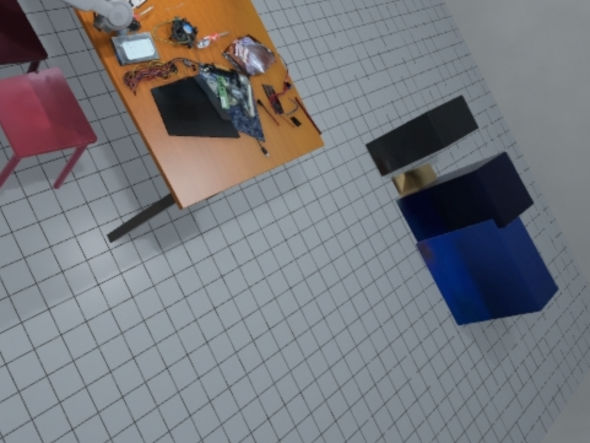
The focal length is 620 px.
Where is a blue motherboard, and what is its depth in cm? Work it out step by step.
Location: (239, 85)
Edge pixels: (215, 62), (263, 134)
Span in the image = √((263 - 215)² + (134 - 62)²) = 87 px
Real span ≈ 31.3 cm
Distance = focal length × real span / span in the image = 620 × 31.3 / 87 = 223.1 cm
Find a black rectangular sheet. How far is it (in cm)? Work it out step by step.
Location: (198, 103)
Edge pixels: (181, 78), (204, 137)
Span in the image = √((204 - 181)² + (137 - 78)²) = 63 px
Real span ≈ 22.1 cm
Distance = focal length × real span / span in the image = 620 × 22.1 / 63 = 217.5 cm
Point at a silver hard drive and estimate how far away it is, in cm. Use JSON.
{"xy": [139, 44], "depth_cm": 205.9}
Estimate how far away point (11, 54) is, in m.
2.084
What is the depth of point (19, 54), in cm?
209.9
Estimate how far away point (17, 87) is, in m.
2.060
